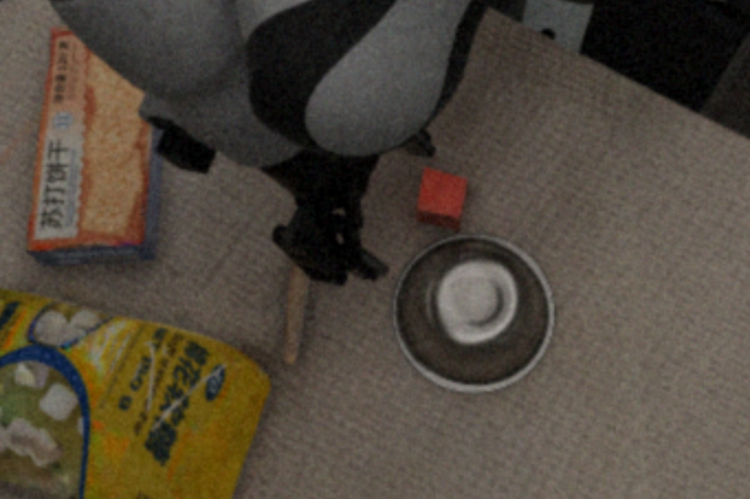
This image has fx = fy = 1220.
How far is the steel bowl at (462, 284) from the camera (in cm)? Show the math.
Actual size: about 13.2 cm
Edge pixels: (392, 313), (555, 313)
Apparent size = 555 - 392 = 163 px
Distance = focal length * actual size / apparent size = 1220 * 13.2 / 163 = 98.8 cm
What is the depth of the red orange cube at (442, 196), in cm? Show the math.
Actual size: about 4.5 cm
Edge pixels: (435, 226), (448, 173)
Apparent size = sqrt((448 - 435)^2 + (226 - 173)^2) = 55 px
Distance = focal length * actual size / apparent size = 1220 * 4.5 / 55 = 99.8 cm
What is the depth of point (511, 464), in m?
0.947
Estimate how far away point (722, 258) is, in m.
0.990
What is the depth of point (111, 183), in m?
0.975
